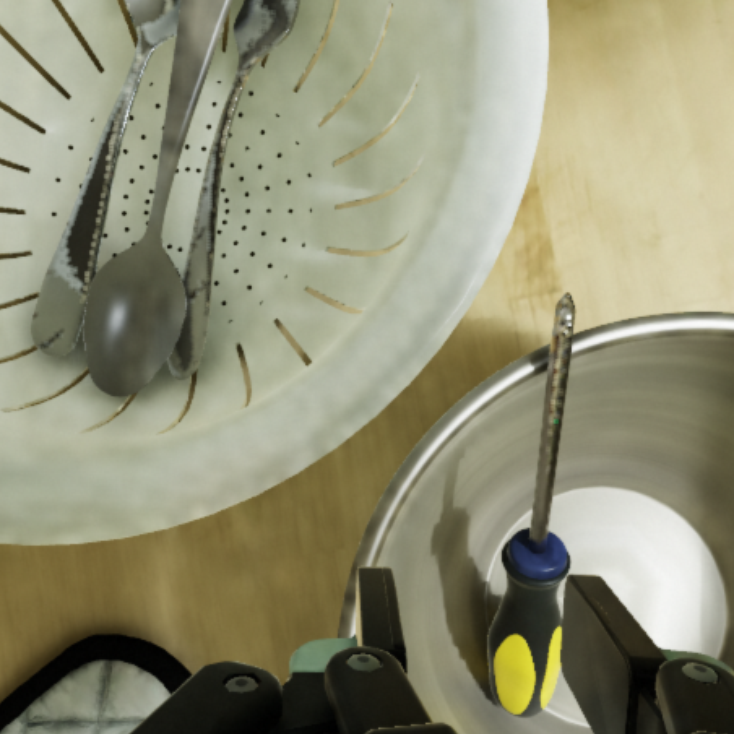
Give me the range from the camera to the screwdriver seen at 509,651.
300 mm or so.
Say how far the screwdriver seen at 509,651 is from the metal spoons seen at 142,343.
Best guess: 188 mm.
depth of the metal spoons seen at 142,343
The camera is 321 mm from the metal spoons seen at 142,343.
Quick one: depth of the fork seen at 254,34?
About 297 mm.
